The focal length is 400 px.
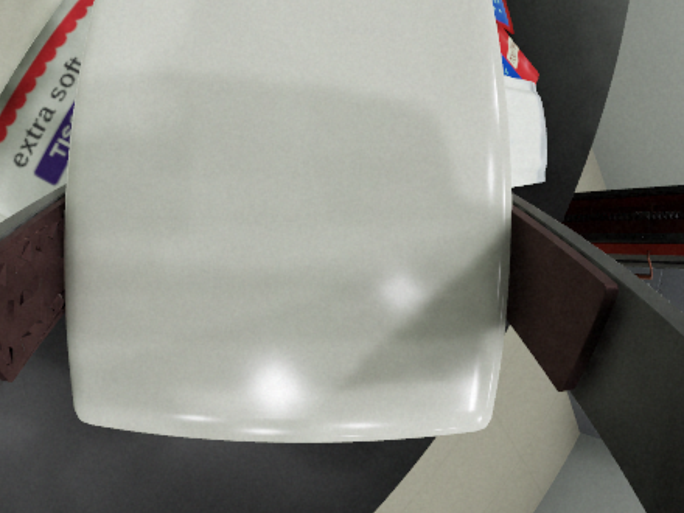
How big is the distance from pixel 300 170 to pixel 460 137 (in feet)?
0.099

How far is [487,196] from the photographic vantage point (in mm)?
71

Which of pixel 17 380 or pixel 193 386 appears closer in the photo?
pixel 193 386

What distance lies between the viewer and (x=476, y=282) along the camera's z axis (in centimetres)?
7.1

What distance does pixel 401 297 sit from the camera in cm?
6.9

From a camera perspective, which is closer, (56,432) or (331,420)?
(331,420)

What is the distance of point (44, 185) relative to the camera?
0.360 ft

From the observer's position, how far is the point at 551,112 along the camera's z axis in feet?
1.122

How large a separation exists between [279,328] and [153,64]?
0.051 meters

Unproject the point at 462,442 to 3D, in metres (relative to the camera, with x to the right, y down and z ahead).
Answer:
(0.500, 0.736, 1.449)

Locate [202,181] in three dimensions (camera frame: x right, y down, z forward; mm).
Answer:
(-22, -12, 61)

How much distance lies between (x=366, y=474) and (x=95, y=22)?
26.4 centimetres

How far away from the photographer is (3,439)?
0.123 meters

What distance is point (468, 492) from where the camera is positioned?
1.522 meters

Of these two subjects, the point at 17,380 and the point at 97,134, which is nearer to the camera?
the point at 97,134

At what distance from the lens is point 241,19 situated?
6.1 centimetres

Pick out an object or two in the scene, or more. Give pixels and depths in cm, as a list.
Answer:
- white rounded block [310,22]: 6.3 cm
